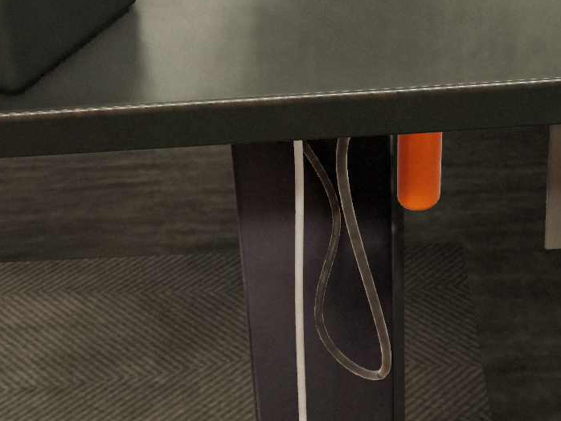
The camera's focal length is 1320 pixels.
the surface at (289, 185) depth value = 28.5 inches
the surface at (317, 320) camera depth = 27.6 inches
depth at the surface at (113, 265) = 67.0 inches
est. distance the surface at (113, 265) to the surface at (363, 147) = 40.7 inches
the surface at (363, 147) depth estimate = 27.9 inches
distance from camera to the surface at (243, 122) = 15.7 inches
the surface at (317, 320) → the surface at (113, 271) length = 40.1 inches
